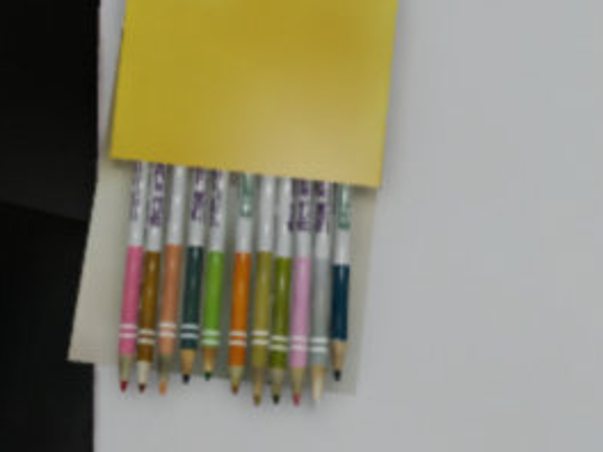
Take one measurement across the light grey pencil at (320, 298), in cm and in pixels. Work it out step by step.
Physical size ~ 9.6 cm
Edges: (316, 410), (325, 180)
Size in the image = sqrt((325 - 316)**2 + (410 - 180)**2) = 230 px
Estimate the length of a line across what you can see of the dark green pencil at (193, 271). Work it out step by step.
Physical size ~ 9.2 cm
Edges: (185, 383), (201, 166)
Size in the image = sqrt((201 - 185)**2 + (383 - 166)**2) = 218 px
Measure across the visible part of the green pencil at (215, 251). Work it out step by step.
Physical size ~ 9.0 cm
Edges: (207, 380), (221, 169)
Size in the image = sqrt((221 - 207)**2 + (380 - 169)**2) = 211 px
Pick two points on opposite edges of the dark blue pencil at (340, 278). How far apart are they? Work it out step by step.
Physical size ~ 8.3 cm
Edges: (337, 380), (344, 182)
Size in the image = sqrt((344 - 337)**2 + (380 - 182)**2) = 198 px
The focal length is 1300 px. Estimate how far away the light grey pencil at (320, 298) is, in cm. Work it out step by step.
Depth = focal length * physical size / size in the image = 1300 * 9.6 / 230 = 54.3 cm
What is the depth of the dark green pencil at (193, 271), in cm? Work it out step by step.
Depth = focal length * physical size / size in the image = 1300 * 9.2 / 218 = 54.9 cm
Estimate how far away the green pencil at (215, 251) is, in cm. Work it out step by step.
Depth = focal length * physical size / size in the image = 1300 * 9.0 / 211 = 55.5 cm
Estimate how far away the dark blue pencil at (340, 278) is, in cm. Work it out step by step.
Depth = focal length * physical size / size in the image = 1300 * 8.3 / 198 = 54.5 cm
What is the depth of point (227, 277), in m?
0.56
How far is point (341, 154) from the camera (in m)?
0.56
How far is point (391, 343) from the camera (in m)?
0.54
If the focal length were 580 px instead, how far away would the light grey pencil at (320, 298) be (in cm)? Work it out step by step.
Depth = focal length * physical size / size in the image = 580 * 9.6 / 230 = 24.2 cm
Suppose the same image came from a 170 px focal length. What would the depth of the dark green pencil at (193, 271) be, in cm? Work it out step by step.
Depth = focal length * physical size / size in the image = 170 * 9.2 / 218 = 7.2 cm
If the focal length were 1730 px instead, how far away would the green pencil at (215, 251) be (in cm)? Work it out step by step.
Depth = focal length * physical size / size in the image = 1730 * 9.0 / 211 = 73.8 cm
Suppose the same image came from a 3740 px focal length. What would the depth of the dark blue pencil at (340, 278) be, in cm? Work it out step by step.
Depth = focal length * physical size / size in the image = 3740 * 8.3 / 198 = 156.8 cm
